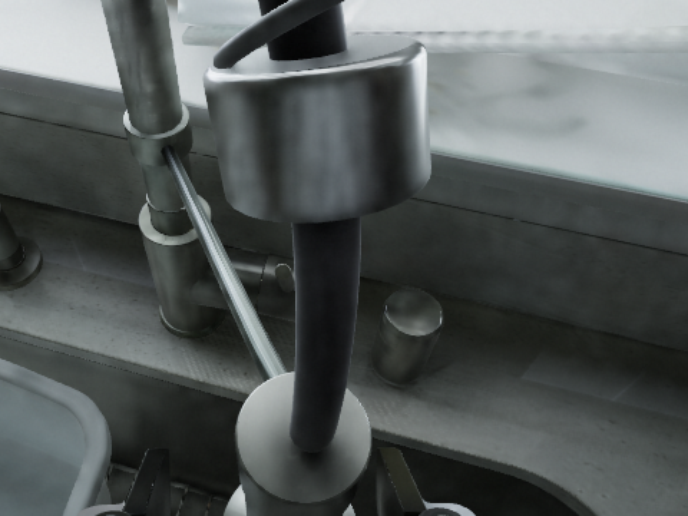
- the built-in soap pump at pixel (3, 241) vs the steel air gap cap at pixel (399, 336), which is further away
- The built-in soap pump.
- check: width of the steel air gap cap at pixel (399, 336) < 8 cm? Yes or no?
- Yes.
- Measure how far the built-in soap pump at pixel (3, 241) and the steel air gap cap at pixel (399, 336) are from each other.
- 30.7 cm
